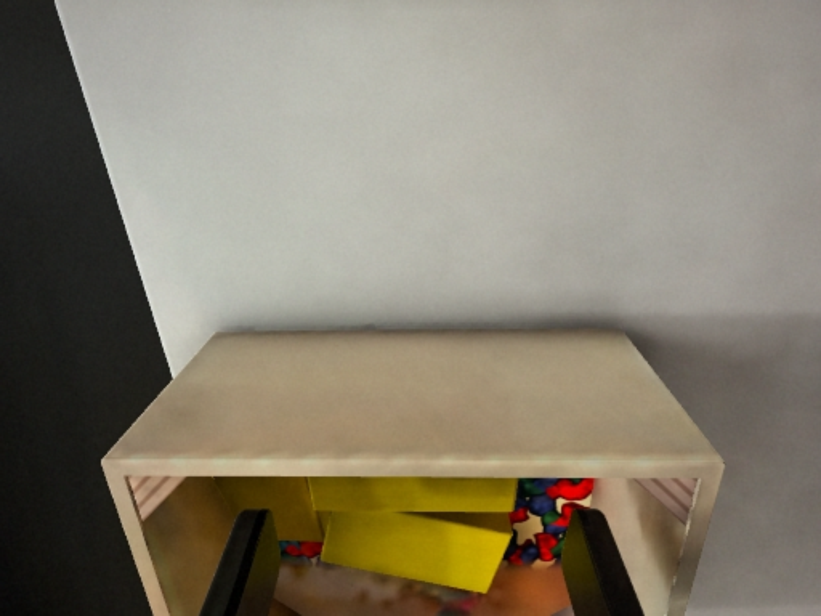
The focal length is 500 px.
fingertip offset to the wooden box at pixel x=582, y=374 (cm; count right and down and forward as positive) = [4.4, -2.6, 2.1]
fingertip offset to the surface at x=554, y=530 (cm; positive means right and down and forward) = [5.0, 5.2, 3.2]
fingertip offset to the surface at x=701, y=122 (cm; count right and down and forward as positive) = [7.6, -8.5, 5.4]
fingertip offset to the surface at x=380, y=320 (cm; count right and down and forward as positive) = [-1.2, -2.5, 5.1]
